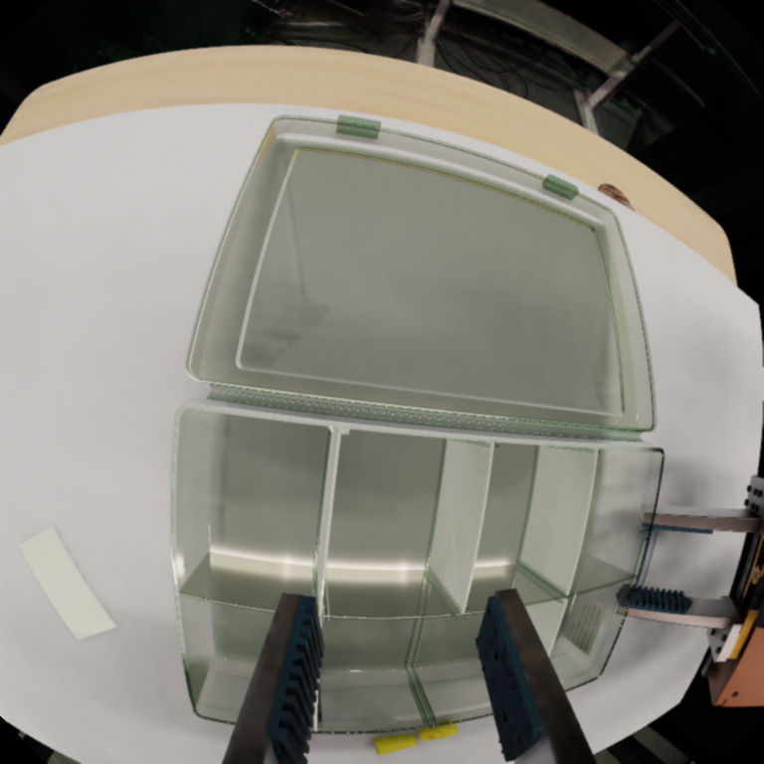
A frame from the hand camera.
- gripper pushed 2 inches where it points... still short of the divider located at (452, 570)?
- No
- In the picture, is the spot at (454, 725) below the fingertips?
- Yes
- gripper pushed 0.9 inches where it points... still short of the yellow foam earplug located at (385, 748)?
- No
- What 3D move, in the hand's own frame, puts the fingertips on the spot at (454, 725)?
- Right 1.5 inches / down 5.8 inches / forward 0.9 inches
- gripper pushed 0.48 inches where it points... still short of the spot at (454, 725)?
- Yes
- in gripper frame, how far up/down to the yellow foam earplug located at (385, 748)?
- Down 5.9 inches
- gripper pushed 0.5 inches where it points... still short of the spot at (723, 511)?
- Yes
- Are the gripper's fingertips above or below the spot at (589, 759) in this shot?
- Above
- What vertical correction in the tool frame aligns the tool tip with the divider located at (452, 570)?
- Down 0.5 inches
